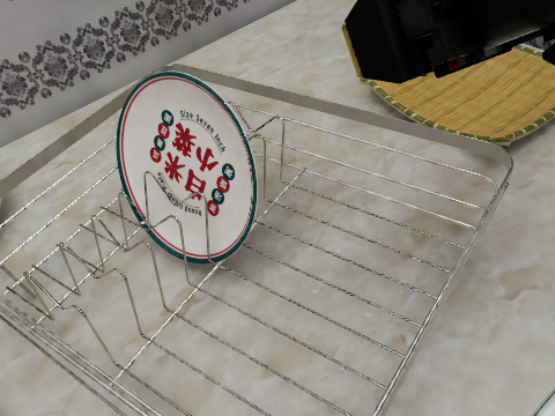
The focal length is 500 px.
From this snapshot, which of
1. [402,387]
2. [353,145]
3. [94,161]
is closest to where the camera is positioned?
[402,387]

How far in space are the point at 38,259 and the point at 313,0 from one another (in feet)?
2.091

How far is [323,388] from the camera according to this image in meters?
0.398

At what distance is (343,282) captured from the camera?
18.28 inches

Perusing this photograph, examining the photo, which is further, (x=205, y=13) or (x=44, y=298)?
(x=205, y=13)

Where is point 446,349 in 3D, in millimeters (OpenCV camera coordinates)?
(139, 116, 400)

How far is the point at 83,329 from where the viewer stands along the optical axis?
0.482 metres

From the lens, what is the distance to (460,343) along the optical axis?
40.2 centimetres

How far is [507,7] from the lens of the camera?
23.5 cm

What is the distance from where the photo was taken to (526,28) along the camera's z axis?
0.244 m

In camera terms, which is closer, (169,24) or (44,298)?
(44,298)

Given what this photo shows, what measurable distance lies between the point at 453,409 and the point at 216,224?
256 millimetres

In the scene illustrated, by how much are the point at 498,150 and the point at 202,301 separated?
296 mm

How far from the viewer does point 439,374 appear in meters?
0.387

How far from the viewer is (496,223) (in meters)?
0.479

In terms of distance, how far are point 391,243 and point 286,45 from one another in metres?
0.441

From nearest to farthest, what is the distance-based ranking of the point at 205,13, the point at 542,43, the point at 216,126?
the point at 216,126 → the point at 542,43 → the point at 205,13

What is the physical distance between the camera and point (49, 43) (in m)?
0.705

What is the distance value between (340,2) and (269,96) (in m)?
0.452

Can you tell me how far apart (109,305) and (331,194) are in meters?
0.254

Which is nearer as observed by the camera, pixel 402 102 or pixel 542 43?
pixel 402 102

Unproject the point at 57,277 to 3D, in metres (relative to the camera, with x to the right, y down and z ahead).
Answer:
(-0.229, 0.073, 0.535)

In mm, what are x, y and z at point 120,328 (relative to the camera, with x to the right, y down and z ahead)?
(-146, 113, 475)
